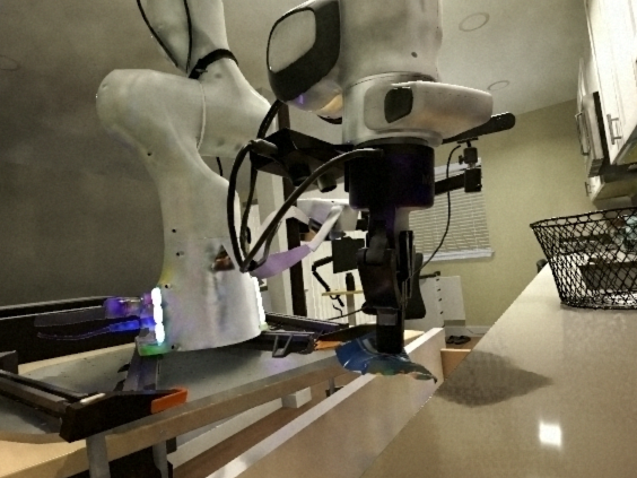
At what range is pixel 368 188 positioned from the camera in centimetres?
29.5

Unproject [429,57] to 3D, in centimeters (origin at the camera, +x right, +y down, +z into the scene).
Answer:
(8.8, -14.5, 28.9)

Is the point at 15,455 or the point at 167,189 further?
the point at 167,189

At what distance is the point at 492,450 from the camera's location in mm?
153

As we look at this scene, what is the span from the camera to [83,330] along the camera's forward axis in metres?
0.797

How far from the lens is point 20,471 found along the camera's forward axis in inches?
11.24

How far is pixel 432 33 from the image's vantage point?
0.945 feet

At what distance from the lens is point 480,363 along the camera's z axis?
271 millimetres

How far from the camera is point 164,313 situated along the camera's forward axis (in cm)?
47.8

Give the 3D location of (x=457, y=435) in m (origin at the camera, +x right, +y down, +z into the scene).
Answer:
(0.064, 0.091, 0.168)

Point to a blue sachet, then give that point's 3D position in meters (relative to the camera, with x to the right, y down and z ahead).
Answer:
[366, 363], at (0.040, 0.103, 0.303)

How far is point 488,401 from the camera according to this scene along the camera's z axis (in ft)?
0.662

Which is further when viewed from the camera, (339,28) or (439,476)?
(339,28)

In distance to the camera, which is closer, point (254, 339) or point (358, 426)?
point (358, 426)

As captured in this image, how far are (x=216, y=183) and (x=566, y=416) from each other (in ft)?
1.482

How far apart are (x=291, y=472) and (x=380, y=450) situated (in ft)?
0.506

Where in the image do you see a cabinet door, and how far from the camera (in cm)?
[616, 31], 134.8 cm

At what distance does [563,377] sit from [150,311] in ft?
1.648

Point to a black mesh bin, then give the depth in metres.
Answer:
(618, 300), 0.449 metres

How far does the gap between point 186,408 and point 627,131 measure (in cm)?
175.2
